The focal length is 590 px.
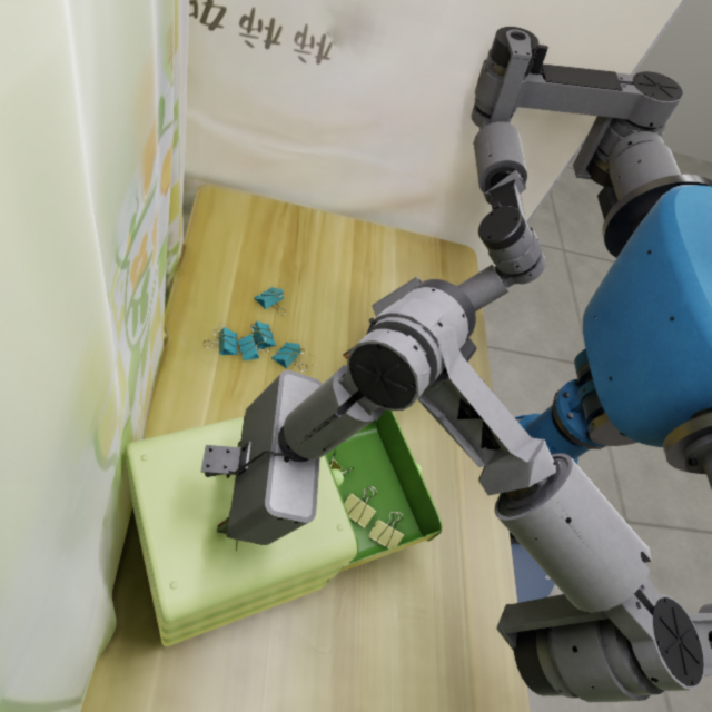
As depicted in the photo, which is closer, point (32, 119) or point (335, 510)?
point (32, 119)

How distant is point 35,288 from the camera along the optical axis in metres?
0.245

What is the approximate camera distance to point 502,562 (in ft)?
2.992

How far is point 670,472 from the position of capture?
2057 mm

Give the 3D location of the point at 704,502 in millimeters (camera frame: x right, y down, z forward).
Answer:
(1209, 507, 2028)

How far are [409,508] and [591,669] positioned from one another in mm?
387

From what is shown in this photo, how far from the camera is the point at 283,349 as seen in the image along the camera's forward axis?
1.003 m

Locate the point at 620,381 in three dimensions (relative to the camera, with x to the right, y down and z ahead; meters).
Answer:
(0.358, 0.034, 0.792)

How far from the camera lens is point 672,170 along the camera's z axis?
0.878 meters

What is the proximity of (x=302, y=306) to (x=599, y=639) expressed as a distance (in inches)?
29.42

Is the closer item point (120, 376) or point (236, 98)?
point (120, 376)

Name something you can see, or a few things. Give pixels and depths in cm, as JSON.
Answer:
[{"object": "olive-yellow binder clip", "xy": [391, 535], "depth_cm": 78.7}]

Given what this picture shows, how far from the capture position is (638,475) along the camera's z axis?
201.2 centimetres

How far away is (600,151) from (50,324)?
38.87 inches

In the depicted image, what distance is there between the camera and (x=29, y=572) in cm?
29.2

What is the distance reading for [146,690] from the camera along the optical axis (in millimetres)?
703

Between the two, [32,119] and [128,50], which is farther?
[128,50]

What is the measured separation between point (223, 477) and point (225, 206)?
26.72 inches
